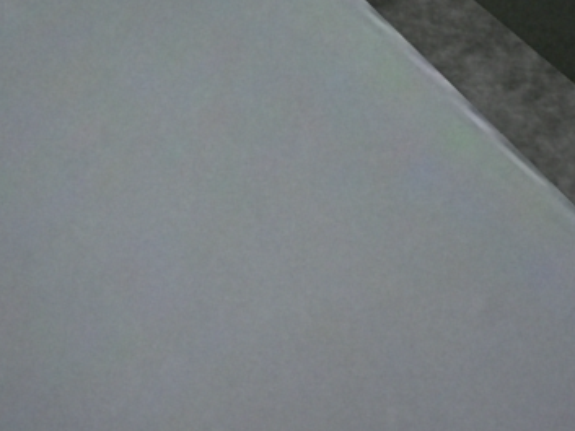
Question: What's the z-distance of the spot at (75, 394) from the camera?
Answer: 10.9 inches

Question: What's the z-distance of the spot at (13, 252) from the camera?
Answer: 11.9 inches

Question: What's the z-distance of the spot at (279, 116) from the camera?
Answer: 13.0 inches

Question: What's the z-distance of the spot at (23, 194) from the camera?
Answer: 12.3 inches

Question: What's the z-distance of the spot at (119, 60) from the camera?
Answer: 13.5 inches

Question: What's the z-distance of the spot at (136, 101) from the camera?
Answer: 13.1 inches

